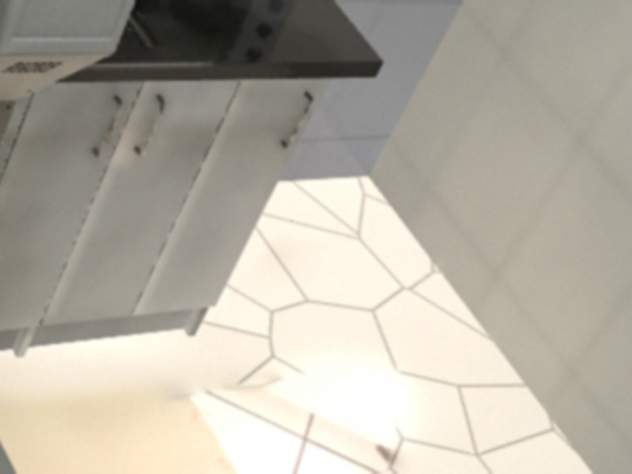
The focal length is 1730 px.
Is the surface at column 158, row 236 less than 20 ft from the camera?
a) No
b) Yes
b
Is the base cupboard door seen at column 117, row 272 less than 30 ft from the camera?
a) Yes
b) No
a
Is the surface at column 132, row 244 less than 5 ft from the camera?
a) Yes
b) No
b
